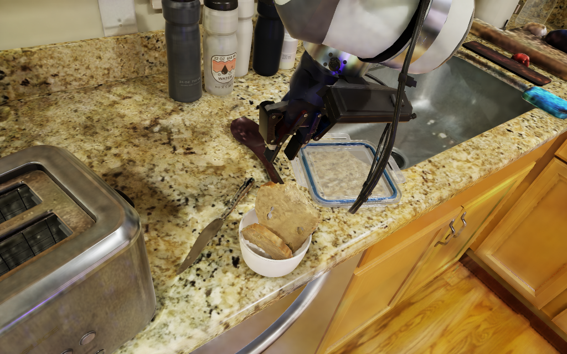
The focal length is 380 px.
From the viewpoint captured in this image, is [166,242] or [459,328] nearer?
[166,242]

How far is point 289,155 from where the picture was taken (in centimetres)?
59.0

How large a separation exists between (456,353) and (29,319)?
1563 millimetres

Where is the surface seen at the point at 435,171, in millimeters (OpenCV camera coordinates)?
(318, -11, 790)

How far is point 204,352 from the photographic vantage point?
1.980 ft

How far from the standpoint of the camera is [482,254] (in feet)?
5.397

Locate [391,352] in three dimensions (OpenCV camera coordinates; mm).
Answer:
(409, 666, 1433)

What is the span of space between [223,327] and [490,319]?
1.502m

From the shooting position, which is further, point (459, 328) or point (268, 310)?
point (459, 328)

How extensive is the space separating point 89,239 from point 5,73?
59.3 cm

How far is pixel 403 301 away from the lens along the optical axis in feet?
5.234

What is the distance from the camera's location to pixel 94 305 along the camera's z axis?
0.360m

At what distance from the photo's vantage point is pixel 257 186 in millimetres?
689

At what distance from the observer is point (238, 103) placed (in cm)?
87.3

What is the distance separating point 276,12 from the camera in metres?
0.860

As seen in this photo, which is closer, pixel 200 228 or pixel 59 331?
pixel 59 331

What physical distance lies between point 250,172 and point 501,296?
1.518 m
